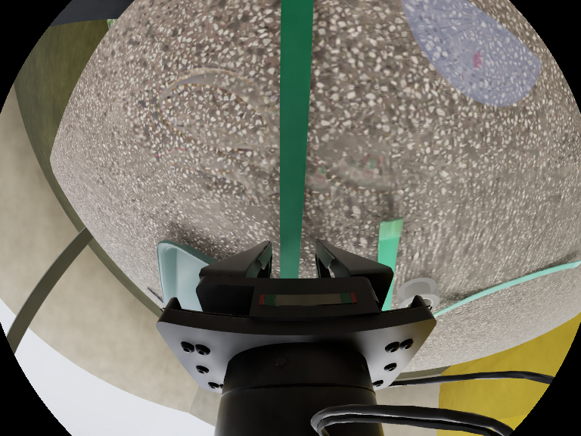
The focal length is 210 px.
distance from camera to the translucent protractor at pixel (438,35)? Approx. 5.7cm
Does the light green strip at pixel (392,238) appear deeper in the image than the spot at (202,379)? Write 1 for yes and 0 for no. 1
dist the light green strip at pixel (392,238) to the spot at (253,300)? Approx. 10.0cm
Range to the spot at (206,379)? Approx. 7.5cm
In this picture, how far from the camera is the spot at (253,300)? Approx. 6.8cm
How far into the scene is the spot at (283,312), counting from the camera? Approx. 6.3cm
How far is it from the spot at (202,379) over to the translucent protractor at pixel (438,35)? Approx. 20.3cm
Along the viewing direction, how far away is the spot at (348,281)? Approx. 7.7cm
